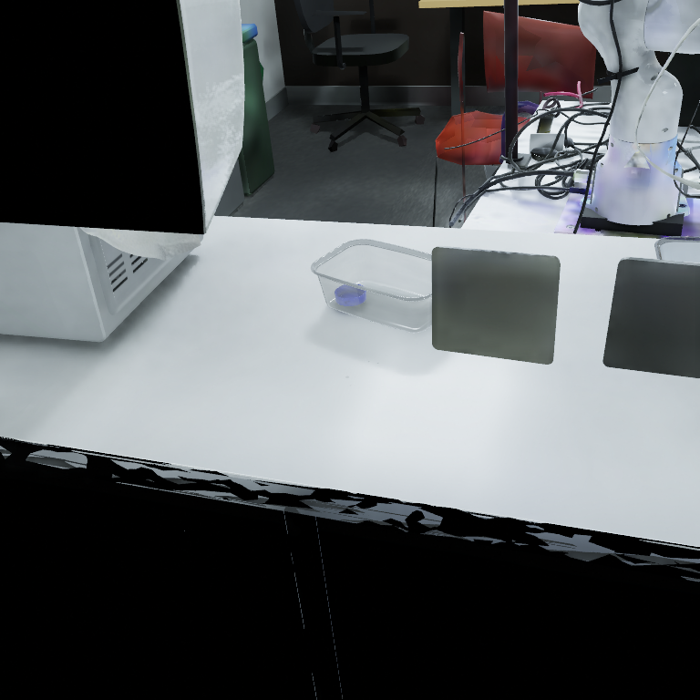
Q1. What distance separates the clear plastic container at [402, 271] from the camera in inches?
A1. 40.3 inches

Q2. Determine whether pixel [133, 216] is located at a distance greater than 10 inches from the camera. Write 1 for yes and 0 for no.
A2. 1

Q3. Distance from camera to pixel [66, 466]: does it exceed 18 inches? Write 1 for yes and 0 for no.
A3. 1

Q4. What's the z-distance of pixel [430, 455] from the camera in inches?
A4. 29.7 inches

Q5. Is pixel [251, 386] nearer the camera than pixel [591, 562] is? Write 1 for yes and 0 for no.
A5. 0

